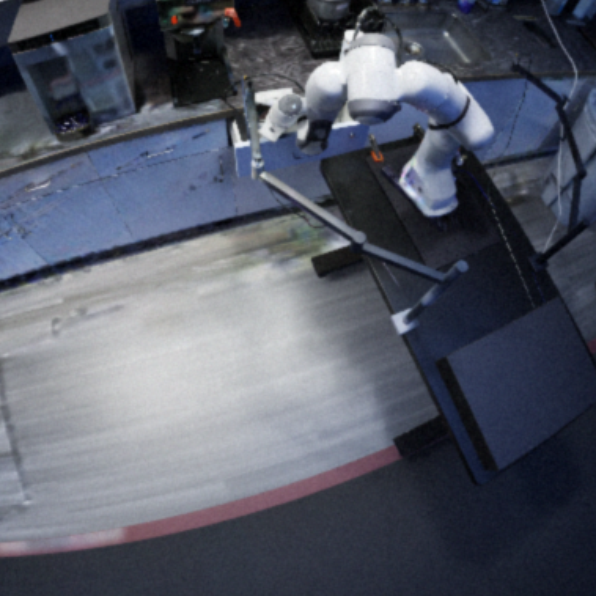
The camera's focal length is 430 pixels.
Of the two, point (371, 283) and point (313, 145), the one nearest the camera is point (313, 145).
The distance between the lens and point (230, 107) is 1.3 m.
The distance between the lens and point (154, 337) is 1.9 m.
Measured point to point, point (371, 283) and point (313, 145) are 1.0 m apart.
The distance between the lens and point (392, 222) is 1.3 m.
